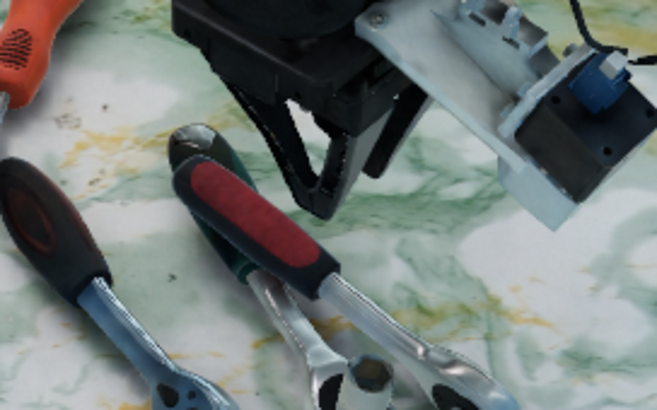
The scene depth at the spot at pixel (223, 312) is 1.44 m.
The Euclidean distance from the spot at pixel (269, 358) to the spot at pixel (549, 389) measures 0.10 m.
From where the picture was taken, the spot at pixel (588, 232) is about 1.48 m away.
In this image, the depth of the spot at pixel (269, 358) is roughly 1.43 m.
